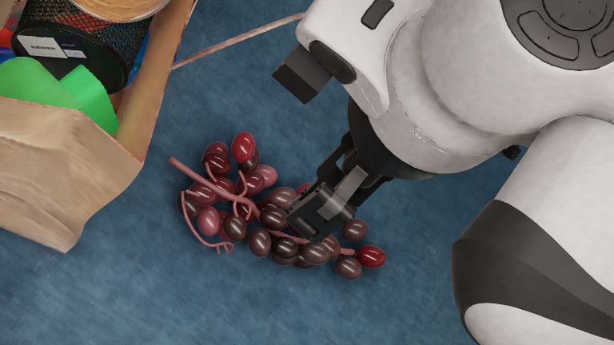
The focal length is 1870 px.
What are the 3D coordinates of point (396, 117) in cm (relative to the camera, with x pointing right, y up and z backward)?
(4.7, 2.9, -99.4)

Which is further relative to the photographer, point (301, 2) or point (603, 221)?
point (301, 2)

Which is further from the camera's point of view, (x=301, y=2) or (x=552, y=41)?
(x=301, y=2)

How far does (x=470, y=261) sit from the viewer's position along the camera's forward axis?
905mm

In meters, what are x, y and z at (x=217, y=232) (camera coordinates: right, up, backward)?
(-0.064, -0.043, -1.330)

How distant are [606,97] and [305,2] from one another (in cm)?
53.1

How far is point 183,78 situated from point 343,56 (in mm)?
374

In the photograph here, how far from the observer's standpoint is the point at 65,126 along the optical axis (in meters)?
1.100

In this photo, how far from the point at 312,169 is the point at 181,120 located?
10.4 cm

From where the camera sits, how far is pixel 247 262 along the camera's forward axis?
1.345 metres

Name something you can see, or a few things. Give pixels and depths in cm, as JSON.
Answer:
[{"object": "brown paper bag", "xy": [37, 190], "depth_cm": 119.6}, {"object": "dark red grapes", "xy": [257, 238], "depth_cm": 131.1}]

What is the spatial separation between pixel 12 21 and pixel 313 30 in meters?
0.315

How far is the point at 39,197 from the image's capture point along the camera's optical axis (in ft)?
3.963

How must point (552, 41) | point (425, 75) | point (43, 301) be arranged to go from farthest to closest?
point (43, 301), point (425, 75), point (552, 41)

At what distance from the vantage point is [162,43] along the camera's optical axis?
3.937 feet

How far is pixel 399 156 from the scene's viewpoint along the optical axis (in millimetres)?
1023

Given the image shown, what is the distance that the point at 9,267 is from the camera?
1.289 metres

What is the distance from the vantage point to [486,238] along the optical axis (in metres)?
0.899
